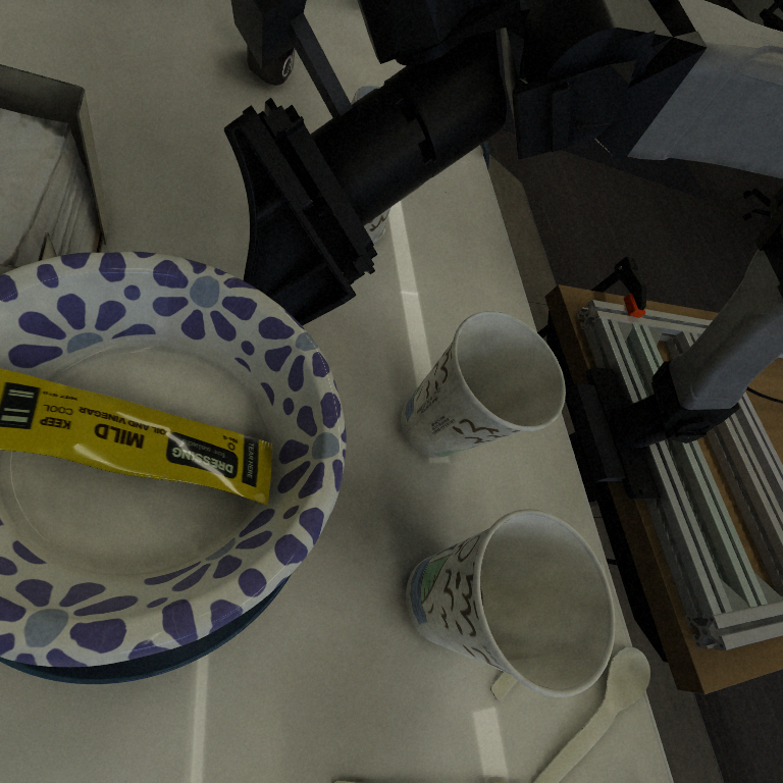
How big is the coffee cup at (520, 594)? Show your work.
Real size ≈ 8.8 cm
Edges: (487, 664), (557, 517)
Apparent size = √((557 - 487)² + (664 - 517)²) = 163 px
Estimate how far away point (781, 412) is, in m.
0.855
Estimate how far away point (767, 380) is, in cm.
88.7
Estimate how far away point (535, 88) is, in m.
0.206
